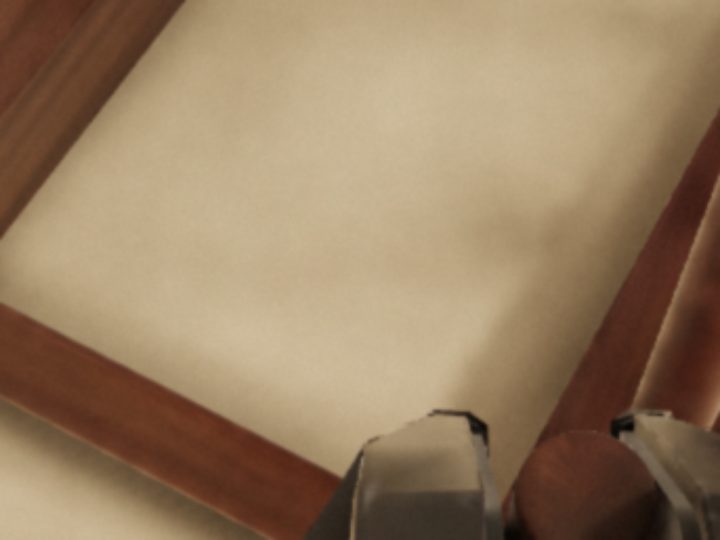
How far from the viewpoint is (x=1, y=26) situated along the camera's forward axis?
0.650ft

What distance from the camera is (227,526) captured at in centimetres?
18.7

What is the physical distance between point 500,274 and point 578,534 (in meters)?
0.121

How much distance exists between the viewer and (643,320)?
0.180 metres

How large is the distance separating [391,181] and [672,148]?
0.039m

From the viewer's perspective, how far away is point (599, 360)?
177 mm

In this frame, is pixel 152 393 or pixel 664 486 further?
pixel 152 393

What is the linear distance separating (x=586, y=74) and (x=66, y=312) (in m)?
0.077

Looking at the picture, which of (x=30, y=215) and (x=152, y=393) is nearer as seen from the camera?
(x=152, y=393)

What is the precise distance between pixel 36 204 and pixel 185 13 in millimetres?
36

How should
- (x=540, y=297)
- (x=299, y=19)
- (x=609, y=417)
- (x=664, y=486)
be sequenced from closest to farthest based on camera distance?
(x=664, y=486), (x=609, y=417), (x=540, y=297), (x=299, y=19)

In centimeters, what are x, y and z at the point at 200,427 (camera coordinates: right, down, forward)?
(-1.8, 1.7, 17.7)

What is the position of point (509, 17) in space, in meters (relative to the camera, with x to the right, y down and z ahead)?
(0.021, -0.035, 0.225)

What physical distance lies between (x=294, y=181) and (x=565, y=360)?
43 millimetres

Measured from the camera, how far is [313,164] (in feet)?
0.696

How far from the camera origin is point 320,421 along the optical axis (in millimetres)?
194

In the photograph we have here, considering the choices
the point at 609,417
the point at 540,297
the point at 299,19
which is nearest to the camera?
the point at 609,417

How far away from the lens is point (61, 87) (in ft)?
0.665

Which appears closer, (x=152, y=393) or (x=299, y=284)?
(x=152, y=393)

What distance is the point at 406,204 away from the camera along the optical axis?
209 millimetres

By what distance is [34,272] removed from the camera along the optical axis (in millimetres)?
203

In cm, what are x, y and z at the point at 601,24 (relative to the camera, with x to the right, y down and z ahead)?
(3.4, -3.5, 22.5)

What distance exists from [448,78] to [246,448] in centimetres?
6.7
